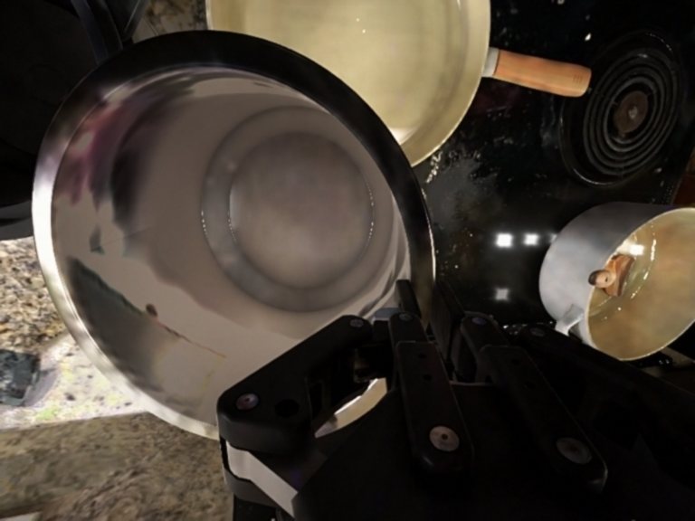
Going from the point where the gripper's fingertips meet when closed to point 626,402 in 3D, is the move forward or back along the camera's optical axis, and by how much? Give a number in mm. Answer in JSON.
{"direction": "back", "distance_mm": 75}

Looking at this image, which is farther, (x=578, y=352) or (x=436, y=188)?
(x=436, y=188)

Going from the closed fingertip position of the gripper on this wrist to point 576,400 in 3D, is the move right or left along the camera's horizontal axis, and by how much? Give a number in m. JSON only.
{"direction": "right", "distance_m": 0.041}

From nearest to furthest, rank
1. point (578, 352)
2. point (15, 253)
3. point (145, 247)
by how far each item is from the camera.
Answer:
point (578, 352), point (145, 247), point (15, 253)

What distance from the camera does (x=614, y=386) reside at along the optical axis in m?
0.094

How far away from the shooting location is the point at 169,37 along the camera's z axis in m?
0.127

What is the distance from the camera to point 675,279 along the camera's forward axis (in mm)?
562

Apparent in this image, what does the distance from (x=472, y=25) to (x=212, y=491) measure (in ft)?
2.117

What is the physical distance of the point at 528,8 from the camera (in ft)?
1.395

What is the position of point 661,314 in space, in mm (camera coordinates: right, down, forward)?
(534, 91, 566)

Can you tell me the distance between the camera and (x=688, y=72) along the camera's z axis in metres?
0.519

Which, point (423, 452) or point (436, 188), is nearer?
point (423, 452)

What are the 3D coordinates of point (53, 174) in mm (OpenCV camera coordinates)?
(-133, -39, 151)

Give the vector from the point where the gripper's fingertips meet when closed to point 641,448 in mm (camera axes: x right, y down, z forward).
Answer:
(40, 29, -82)

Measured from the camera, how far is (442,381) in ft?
0.272

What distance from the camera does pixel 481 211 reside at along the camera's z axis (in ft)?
1.671

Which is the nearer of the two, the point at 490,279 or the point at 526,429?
the point at 526,429

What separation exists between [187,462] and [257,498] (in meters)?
0.484

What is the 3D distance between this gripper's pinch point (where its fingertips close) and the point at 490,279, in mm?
440

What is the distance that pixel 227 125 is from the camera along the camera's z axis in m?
0.264

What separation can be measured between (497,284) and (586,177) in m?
0.218

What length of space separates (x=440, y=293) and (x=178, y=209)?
224 millimetres

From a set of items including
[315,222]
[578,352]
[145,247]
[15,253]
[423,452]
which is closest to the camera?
[423,452]

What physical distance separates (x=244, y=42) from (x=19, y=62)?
0.371 m

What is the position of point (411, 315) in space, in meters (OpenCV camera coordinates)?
(0.024, 0.020, 0.124)

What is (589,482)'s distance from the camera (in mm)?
61

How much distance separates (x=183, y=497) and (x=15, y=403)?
29.5 cm
